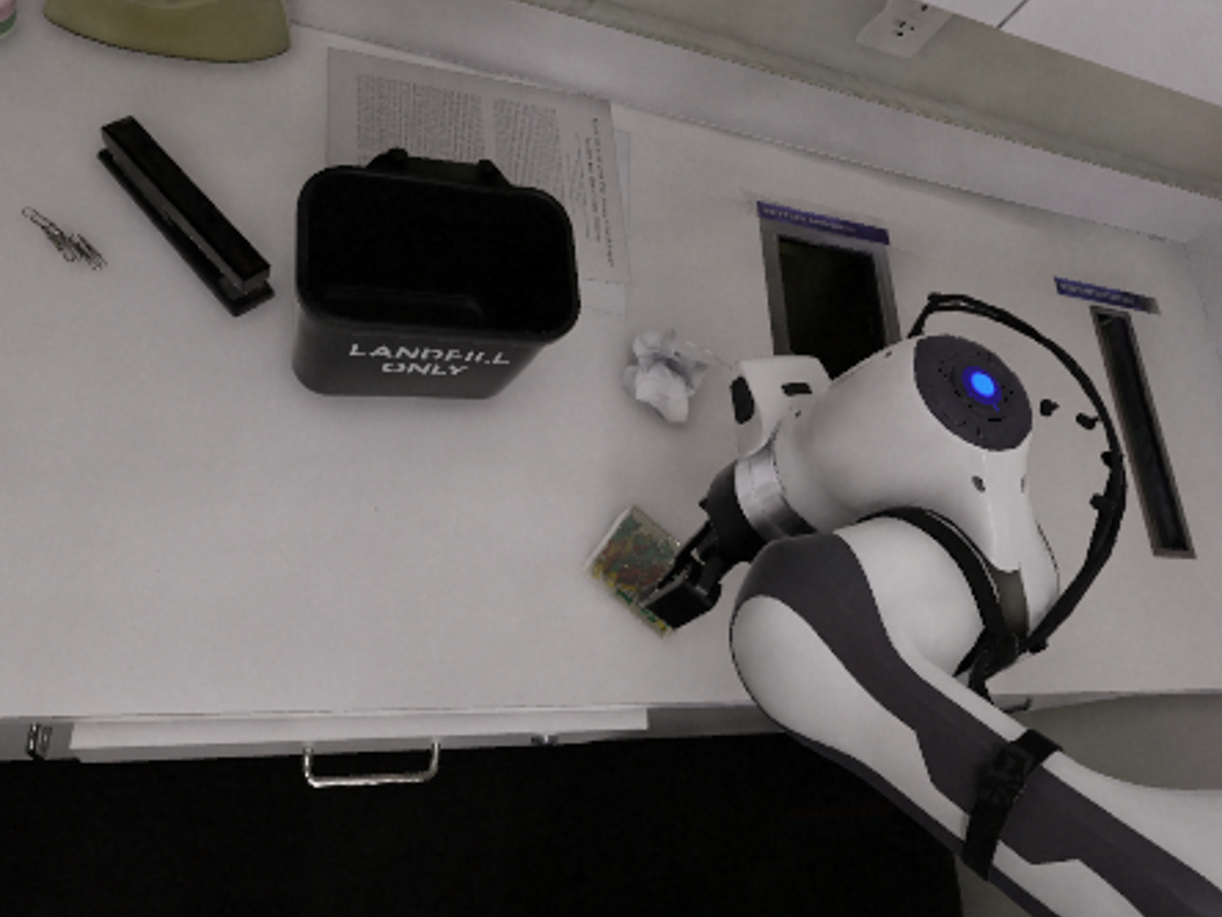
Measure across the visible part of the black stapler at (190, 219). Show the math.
Physical size ≈ 17.0 cm
Edge pixels: (108, 123), (261, 302)
Size in the image = √((261 − 108)² + (302 − 123)²) = 235 px
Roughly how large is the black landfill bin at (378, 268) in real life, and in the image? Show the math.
Physical size ≈ 19.2 cm
Edge pixels: (295, 269), (577, 277)
Size in the image = √((577 − 295)² + (277 − 269)²) = 282 px
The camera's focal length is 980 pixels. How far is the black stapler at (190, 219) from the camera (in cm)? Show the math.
Depth = focal length × physical size ÷ size in the image = 980 × 17.0 ÷ 235 = 70.9 cm
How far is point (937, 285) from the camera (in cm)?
113.1
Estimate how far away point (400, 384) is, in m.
0.748
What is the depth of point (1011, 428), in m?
0.484
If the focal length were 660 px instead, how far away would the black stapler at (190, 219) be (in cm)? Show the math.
Depth = focal length × physical size ÷ size in the image = 660 × 17.0 ÷ 235 = 47.7 cm
